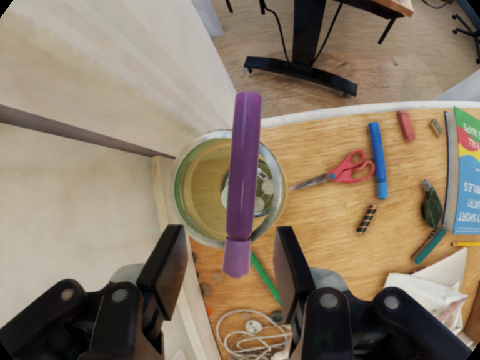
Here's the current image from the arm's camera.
Please give the horizontal and the vertical move that line up the jaws with the blue marker at column 379, row 154. Answer in m. Format: JSON Use signs: + is left and down. Answer: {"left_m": -0.215, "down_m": -0.011}
For this image, determine the depth of the battery. Answer in m. Format: JSON Answer: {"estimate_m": 0.253}
Tell me whether the red scissors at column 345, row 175 or the purple marker at column 240, row 217 is closer to the end effector's fingertips. Format: JSON Answer: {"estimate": "purple marker"}
How far must I push the gripper forward so the fingertips line up with the green correction tape at column 431, row 217? Answer in m. Format: JSON Answer: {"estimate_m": 0.112}
Compute the x-y correction (gripper frame, no approach) needed to point the gripper at the spot at column 214, row 241. Answer in m. Format: JSON Use signs: + is left and down. Answer: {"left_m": 0.014, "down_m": 0.030}
How far apart sideways are the gripper tips and the battery, and in what direction? Answer in m. Format: JSON Positive means left. Answer: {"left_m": -0.188}
Compared with the jaws, is the green correction tape at column 431, row 217 on the left or the right? Format: JSON Answer: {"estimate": "right"}
What is the depth gap between the gripper fingertips and the blue marker at column 379, row 154, along the approach direction only? Answer in m. Format: JSON Answer: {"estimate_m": 0.173}
